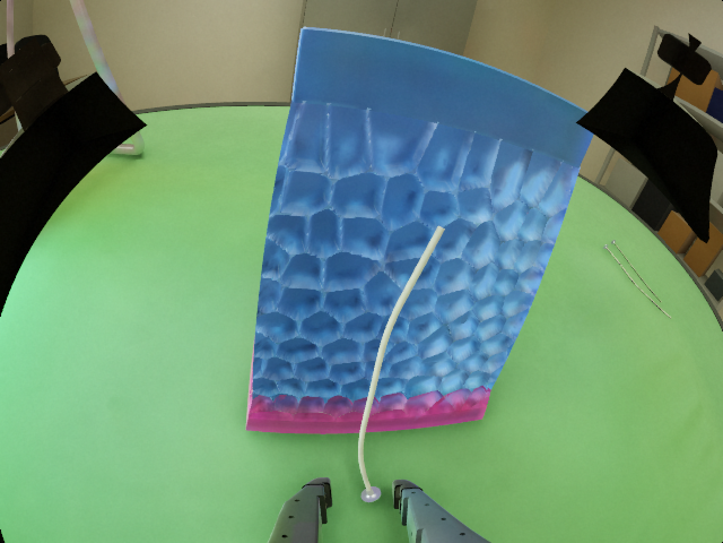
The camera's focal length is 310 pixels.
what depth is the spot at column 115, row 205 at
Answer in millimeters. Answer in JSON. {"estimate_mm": 243}
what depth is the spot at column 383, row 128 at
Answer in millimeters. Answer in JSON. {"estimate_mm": 73}
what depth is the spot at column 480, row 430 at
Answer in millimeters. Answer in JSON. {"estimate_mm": 152}
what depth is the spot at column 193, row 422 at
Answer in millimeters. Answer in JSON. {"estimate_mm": 128}
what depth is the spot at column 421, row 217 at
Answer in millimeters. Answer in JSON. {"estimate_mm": 86}
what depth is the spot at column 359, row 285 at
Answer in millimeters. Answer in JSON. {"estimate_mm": 95}
